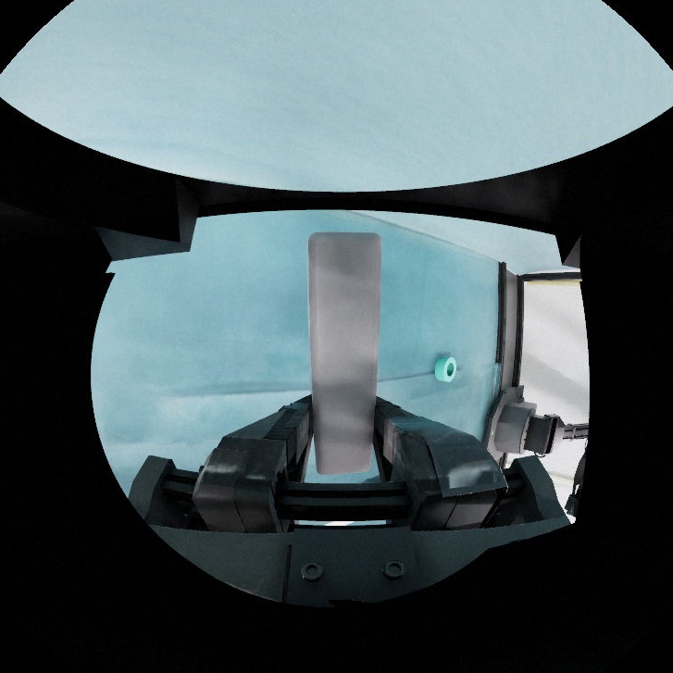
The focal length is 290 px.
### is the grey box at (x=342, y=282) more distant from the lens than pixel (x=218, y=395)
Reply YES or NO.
NO

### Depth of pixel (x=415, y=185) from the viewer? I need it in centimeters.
30.8 cm

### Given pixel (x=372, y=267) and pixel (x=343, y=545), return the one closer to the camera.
Pixel (x=343, y=545)

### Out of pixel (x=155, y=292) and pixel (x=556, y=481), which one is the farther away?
Pixel (x=556, y=481)

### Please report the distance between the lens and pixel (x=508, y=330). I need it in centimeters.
72.2 cm

